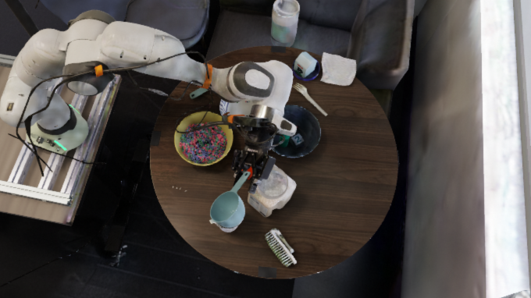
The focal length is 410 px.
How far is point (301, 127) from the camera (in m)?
1.292
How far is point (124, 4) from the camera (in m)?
2.310
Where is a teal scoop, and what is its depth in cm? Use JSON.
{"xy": [232, 212], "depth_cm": 108.8}
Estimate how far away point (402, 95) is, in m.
2.562
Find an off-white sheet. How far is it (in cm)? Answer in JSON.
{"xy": [344, 76], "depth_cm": 136.7}
